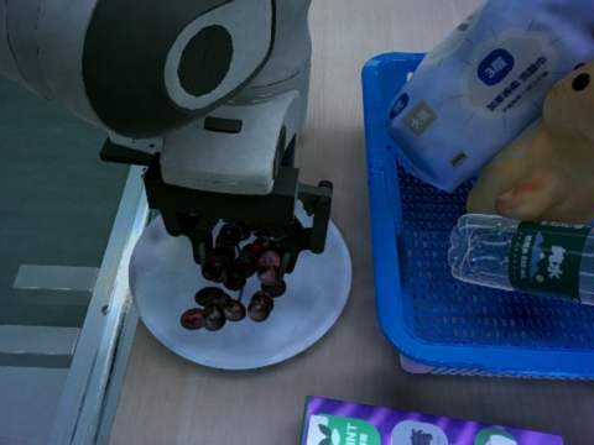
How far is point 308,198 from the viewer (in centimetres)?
44.2

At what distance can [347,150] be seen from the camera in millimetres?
669

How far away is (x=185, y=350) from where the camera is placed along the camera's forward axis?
48.8 centimetres

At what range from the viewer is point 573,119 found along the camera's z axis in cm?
45.5

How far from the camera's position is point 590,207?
1.645 feet

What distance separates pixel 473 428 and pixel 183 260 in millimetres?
297

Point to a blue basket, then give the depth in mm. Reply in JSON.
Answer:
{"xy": [392, 299], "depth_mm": 421}

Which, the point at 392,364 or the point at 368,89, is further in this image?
the point at 368,89

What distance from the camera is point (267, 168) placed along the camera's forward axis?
0.322 metres

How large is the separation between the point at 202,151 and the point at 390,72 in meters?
0.344

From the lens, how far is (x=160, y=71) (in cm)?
23.6

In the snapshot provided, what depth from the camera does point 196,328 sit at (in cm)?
46.9

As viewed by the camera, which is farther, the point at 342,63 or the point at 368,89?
the point at 342,63

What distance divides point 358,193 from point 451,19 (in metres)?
0.379

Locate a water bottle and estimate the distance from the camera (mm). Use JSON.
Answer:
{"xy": [486, 245], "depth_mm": 501}

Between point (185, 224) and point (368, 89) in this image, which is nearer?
point (185, 224)

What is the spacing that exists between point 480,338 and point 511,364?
0.127 metres

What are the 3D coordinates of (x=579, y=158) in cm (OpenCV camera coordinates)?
(22.6, -5.1, 46.9)

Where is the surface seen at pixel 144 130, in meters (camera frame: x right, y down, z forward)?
(-0.068, -0.041, 0.261)

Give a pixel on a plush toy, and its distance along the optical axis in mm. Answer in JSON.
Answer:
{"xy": [545, 163], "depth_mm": 494}
